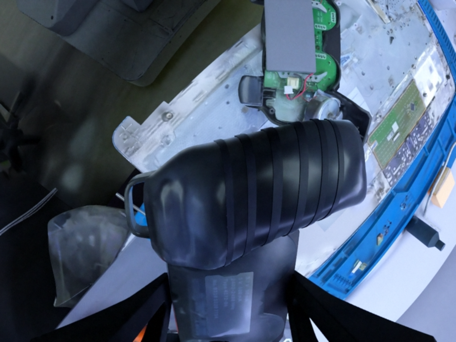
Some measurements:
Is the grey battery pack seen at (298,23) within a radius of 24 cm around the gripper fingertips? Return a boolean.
true
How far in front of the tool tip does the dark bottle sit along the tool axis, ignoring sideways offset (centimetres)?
roughly 10.1 cm
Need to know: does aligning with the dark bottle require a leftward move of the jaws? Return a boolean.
false
